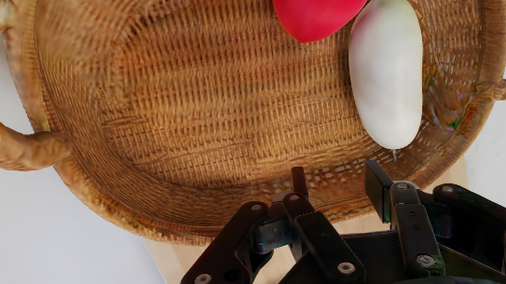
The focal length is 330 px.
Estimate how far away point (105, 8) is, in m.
0.244
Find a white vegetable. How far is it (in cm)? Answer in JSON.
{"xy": [392, 66], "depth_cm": 25.9}
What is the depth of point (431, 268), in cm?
10.1
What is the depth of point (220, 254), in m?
0.123
